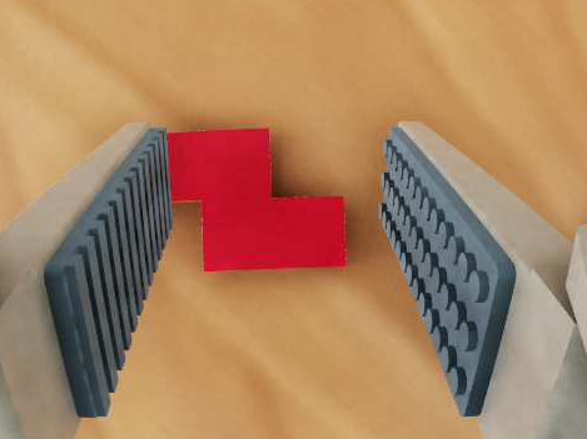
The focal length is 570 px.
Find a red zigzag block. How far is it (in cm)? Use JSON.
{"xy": [239, 230], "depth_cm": 11.7}
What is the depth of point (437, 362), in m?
0.12
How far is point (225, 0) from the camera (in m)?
0.12
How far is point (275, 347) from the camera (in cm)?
12.4
